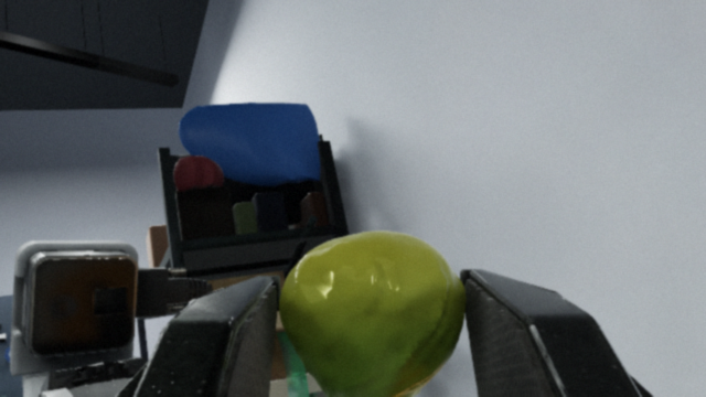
Which has more distance from the camera: the green lollipop at (387,334) or the point at (601,299)?
the point at (601,299)
What is the depth value of the point at (619,86)?
about 877 millimetres
Tell me how far it is between the green lollipop at (387,334) and the point at (521,158).
about 1064 millimetres
Depth to the point at (55,336), please.
about 241 millimetres
Which one's further back, the point at (612,293) or the point at (521,158)?
the point at (521,158)
The point at (414,333) further away than the point at (685,349)?
no
dist the point at (612,293) to the point at (55,336)?
about 866 millimetres
